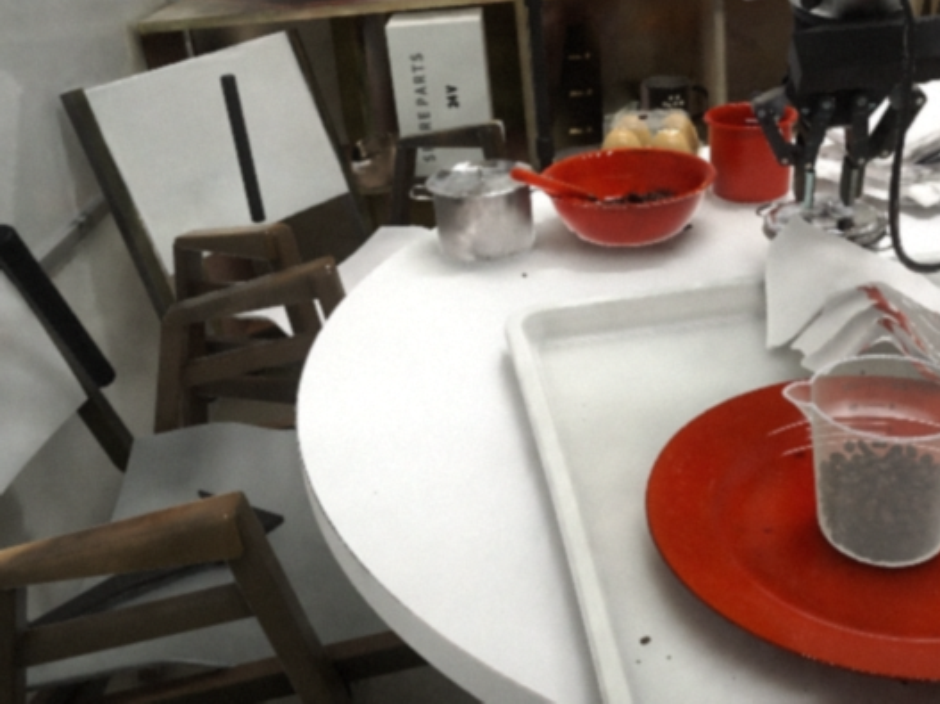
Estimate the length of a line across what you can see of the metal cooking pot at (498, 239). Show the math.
Real size: about 6.1 cm
Edges: (474, 263), (476, 197)
Apparent size = sqrt((476 - 474)^2 + (263 - 197)^2) = 66 px
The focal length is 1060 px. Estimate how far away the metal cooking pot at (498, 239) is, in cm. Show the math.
Distance = focal length * real size / apparent size = 1060 * 6.1 / 66 = 98.0 cm
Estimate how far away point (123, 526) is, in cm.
84.7
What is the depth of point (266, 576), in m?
0.86
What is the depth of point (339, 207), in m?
2.37
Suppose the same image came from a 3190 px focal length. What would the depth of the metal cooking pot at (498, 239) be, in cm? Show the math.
Distance = focal length * real size / apparent size = 3190 * 6.1 / 66 = 294.8 cm
